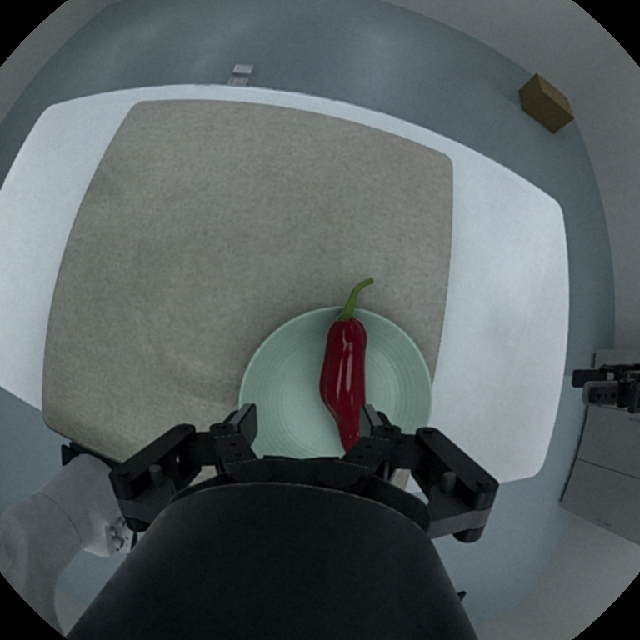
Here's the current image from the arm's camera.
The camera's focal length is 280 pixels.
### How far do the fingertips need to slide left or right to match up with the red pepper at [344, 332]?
Right by 29 millimeters.

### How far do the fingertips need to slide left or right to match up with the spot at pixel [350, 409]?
Right by 36 millimeters.

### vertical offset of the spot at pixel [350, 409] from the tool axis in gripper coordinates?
Down by 23 millimeters.

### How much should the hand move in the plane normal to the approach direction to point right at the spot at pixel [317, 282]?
Right by 5 millimeters, up by 98 millimeters.

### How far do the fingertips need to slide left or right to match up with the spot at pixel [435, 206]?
Right by 158 millimeters.

